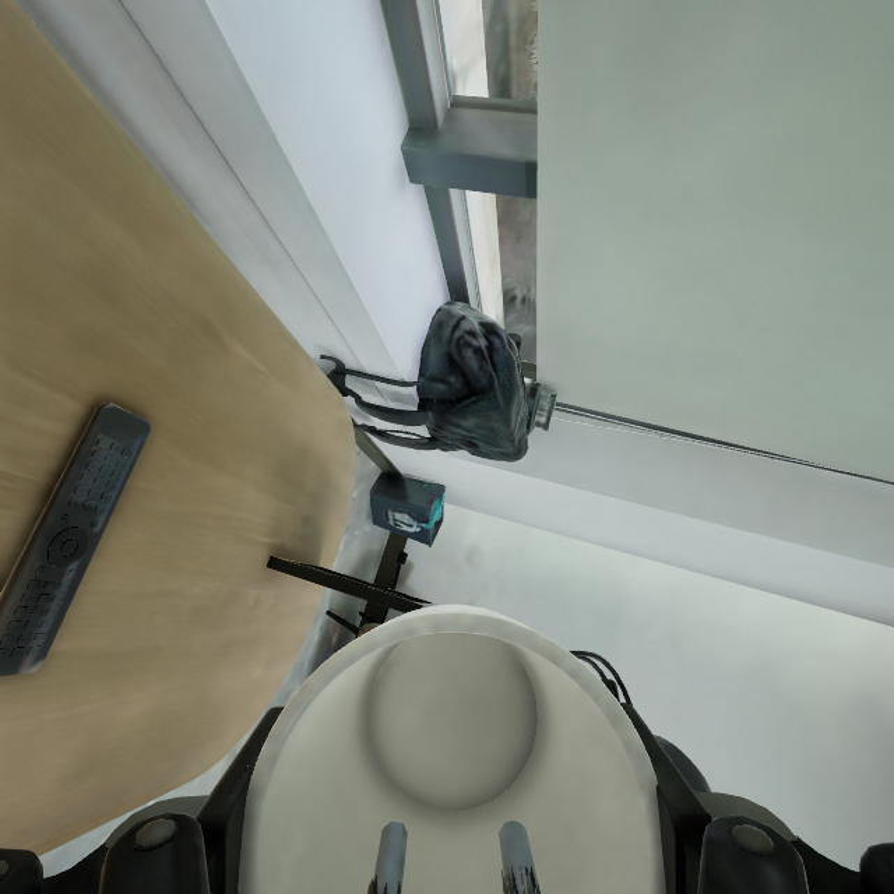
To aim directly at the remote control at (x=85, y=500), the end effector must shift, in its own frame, up.
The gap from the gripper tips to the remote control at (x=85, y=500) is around 0.337 m.
